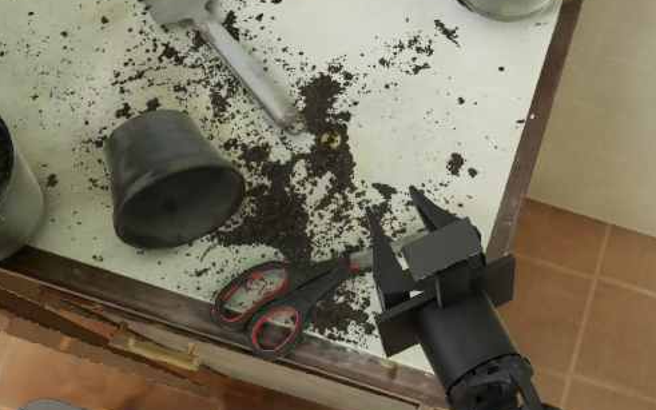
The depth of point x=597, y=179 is 142 cm.
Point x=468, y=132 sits 71 cm from the camera.
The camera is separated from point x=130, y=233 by 67 cm.
